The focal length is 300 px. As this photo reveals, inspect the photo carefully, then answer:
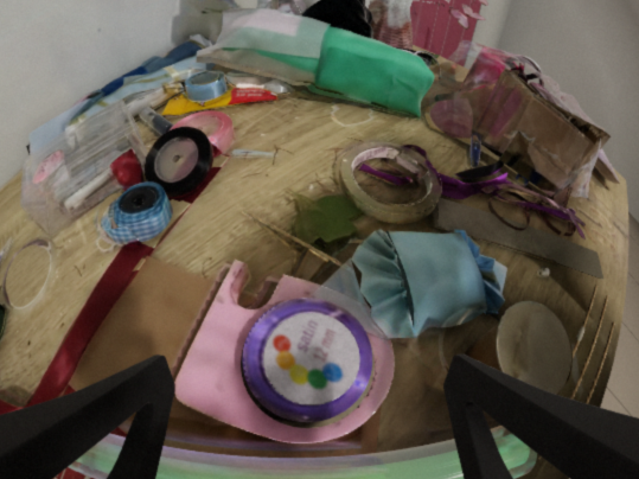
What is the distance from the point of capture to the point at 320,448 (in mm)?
148

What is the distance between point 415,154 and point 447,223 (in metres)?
0.080

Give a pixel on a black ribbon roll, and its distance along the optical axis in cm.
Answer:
[176,157], 25.6 cm

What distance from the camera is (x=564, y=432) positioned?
3.2cm

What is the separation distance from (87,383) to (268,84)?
373mm

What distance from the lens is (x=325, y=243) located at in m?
0.224

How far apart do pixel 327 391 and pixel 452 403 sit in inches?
2.87

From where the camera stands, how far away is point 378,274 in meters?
0.179

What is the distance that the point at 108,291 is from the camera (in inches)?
7.79

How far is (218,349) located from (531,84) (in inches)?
16.80

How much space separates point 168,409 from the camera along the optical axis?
7.1 cm

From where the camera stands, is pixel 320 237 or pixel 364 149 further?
pixel 364 149

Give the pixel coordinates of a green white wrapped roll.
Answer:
[268, 36]

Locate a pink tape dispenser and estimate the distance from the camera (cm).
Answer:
(215, 355), 15.5 cm

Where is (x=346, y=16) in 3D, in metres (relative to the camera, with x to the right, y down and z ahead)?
(0.040, -0.301, 0.324)

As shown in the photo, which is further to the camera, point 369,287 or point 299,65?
point 299,65

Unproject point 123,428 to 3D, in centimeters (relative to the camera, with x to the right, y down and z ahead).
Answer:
(-13.0, 12.7, 14.1)

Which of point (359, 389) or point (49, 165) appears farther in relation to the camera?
point (49, 165)

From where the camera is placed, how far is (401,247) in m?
0.191

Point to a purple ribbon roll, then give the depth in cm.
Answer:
(334, 359), 14.2 cm

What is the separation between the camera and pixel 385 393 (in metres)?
0.147
